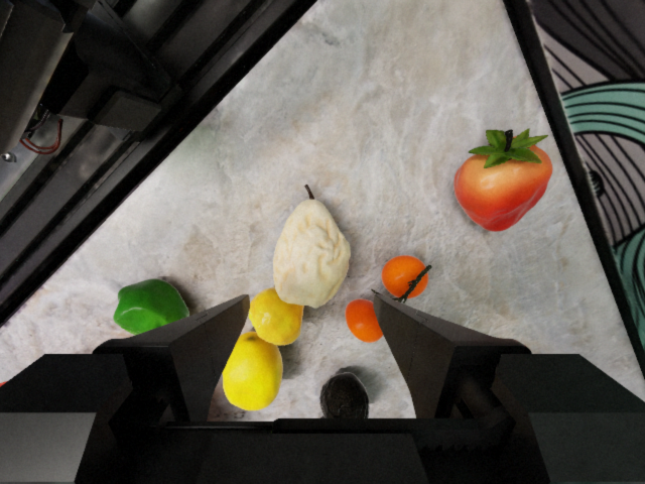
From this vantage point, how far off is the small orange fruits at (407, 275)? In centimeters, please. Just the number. 21.0
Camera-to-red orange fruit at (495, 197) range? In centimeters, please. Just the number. 17.1
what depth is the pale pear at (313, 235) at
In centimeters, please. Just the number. 17.3
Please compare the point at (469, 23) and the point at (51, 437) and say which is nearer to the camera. point at (51, 437)
